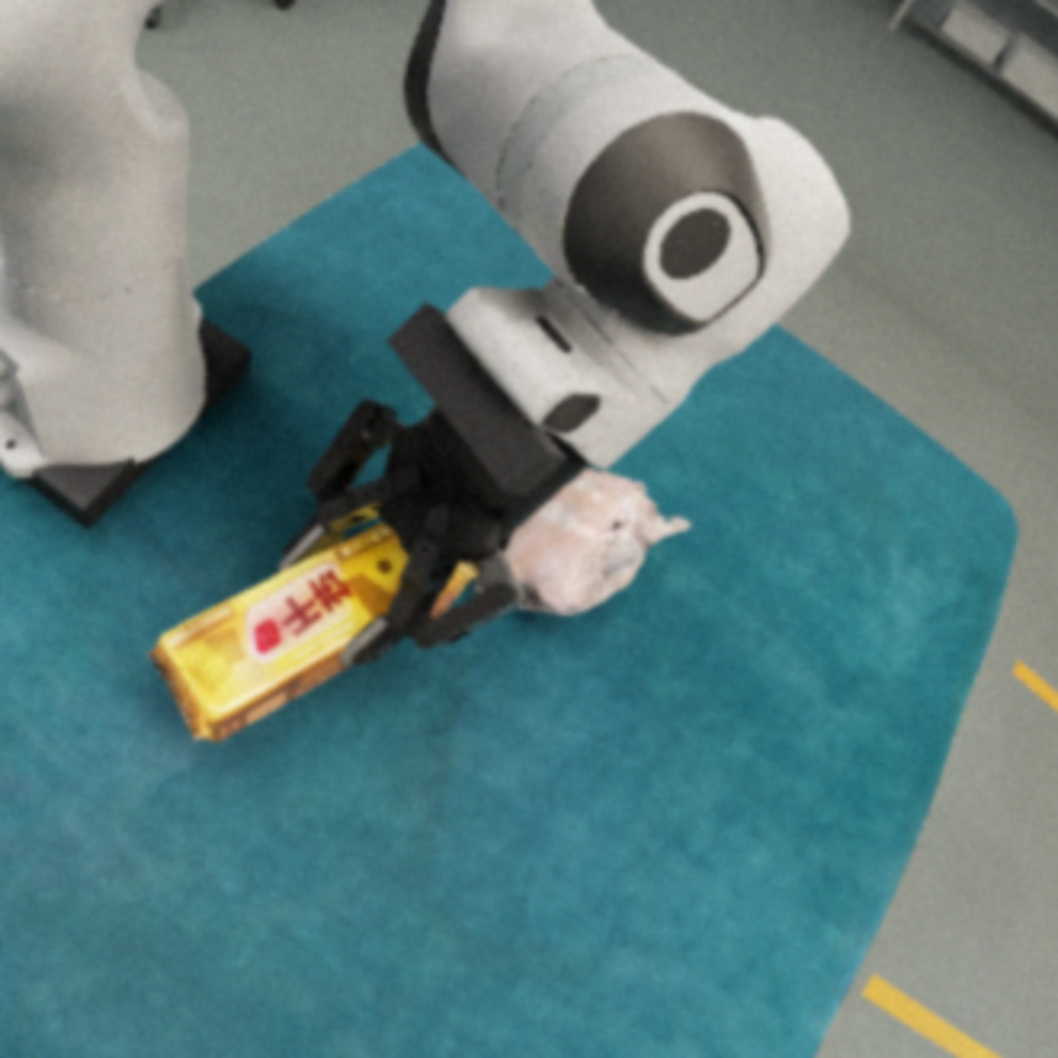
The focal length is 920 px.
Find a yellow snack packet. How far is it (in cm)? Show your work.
Position in the image: (209, 658)
Edge pixels: (264, 580), (321, 682)
Apparent size = √((321 − 264)² + (682 − 580)²) = 117 px
Actual size ≈ 6.4 cm
Depth = focal length × actual size / apparent size = 920 × 6.4 / 117 = 50.3 cm
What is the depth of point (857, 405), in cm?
81.0
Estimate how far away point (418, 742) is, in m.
0.553
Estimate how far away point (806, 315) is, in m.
2.012
